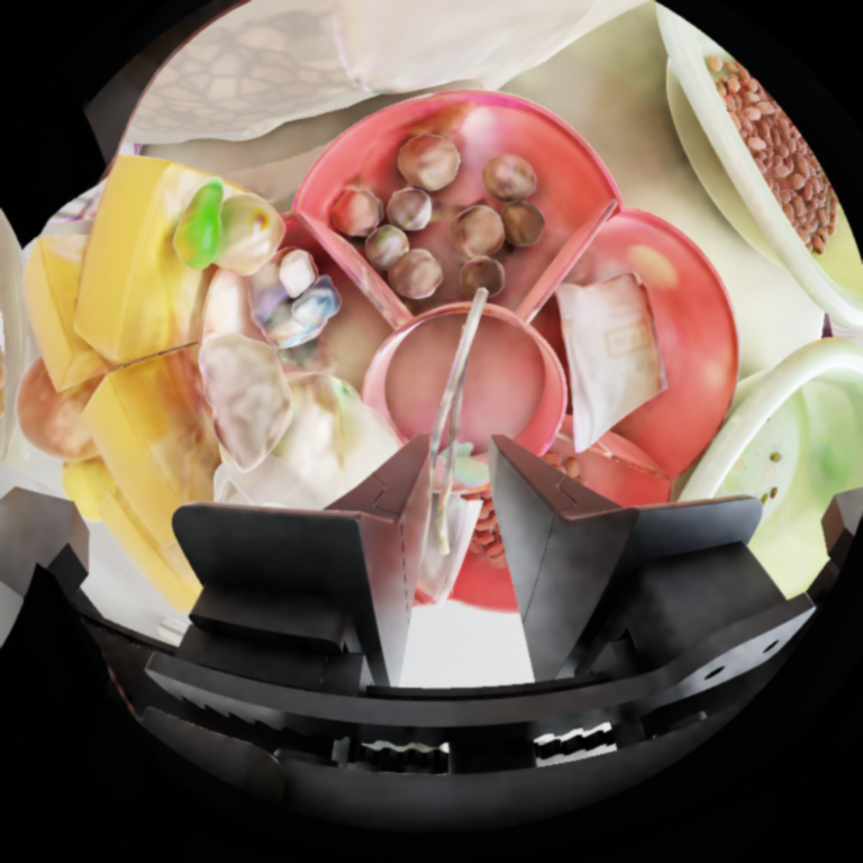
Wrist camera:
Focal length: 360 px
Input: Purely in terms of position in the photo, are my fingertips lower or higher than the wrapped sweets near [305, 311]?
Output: lower
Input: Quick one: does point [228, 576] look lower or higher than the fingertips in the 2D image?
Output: lower
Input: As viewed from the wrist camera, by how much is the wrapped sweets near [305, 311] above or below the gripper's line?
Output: 3.8 cm up
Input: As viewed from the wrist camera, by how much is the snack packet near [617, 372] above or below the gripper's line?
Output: 1.2 cm up
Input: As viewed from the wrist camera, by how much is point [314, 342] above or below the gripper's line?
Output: 1.4 cm up
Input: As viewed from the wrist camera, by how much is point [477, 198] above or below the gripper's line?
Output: 9.3 cm up
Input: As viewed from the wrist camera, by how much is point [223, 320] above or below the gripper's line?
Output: 3.5 cm up
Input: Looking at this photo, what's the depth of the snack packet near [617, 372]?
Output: 15.5 cm
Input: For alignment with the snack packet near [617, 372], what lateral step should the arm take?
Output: 8.0 cm right
